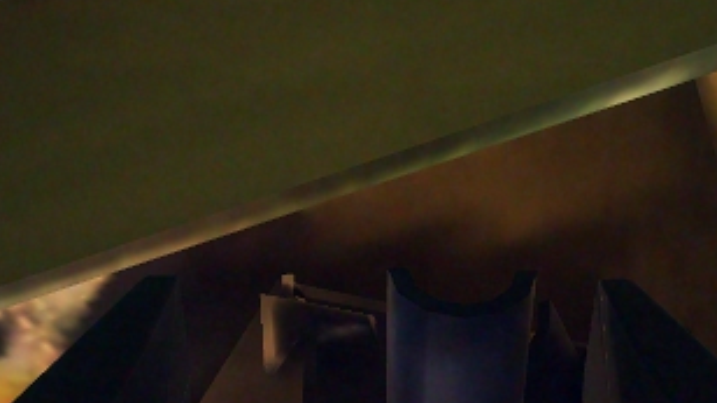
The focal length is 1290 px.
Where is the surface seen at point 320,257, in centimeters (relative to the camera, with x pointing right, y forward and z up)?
(-0.6, 20.1, -0.9)

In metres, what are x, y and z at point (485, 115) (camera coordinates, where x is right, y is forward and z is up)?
(0.012, 0.119, 0.008)

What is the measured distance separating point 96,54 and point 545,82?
58 mm

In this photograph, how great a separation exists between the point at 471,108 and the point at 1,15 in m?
0.074

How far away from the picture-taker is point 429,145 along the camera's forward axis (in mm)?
119

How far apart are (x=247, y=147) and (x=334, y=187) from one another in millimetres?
12

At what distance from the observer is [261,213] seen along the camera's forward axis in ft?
0.405

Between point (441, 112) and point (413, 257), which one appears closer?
point (441, 112)

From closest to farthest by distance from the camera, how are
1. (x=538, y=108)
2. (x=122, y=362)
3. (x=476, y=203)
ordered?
(x=122, y=362)
(x=538, y=108)
(x=476, y=203)

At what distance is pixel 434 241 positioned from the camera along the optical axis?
0.201 metres

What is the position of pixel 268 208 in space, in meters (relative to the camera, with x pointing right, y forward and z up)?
(-0.009, 0.123, -0.001)

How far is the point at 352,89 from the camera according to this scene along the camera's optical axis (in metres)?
0.129

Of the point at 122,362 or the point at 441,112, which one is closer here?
the point at 122,362

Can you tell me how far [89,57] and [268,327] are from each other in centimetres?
4.9

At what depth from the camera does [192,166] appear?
13.0cm

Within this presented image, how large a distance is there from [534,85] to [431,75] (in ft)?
0.037

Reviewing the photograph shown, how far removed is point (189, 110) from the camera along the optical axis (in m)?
0.137

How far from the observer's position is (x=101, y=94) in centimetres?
14.5

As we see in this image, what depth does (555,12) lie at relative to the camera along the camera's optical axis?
126 millimetres

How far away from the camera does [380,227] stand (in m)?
0.198

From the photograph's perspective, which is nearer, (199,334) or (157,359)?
(157,359)

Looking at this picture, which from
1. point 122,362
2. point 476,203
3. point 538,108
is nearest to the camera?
point 122,362

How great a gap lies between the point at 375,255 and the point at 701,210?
52 mm
